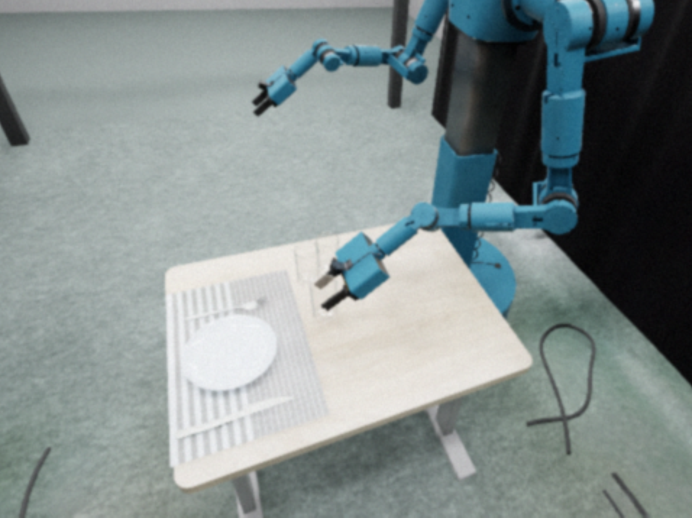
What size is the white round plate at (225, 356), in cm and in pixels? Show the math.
True size ≈ 20.0 cm
Edges: (182, 353), (275, 353)
Size in pixels = 275 − 182 = 93 px
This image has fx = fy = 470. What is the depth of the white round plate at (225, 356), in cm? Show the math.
Depth = focal length × true size ÷ size in pixels = 470 × 20.0 ÷ 93 = 101.1 cm
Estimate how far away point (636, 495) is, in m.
1.495
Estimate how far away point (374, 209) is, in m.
2.538
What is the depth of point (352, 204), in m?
2.550
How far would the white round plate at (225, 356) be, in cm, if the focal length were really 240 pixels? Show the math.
Depth = focal length × true size ÷ size in pixels = 240 × 20.0 ÷ 93 = 51.6 cm
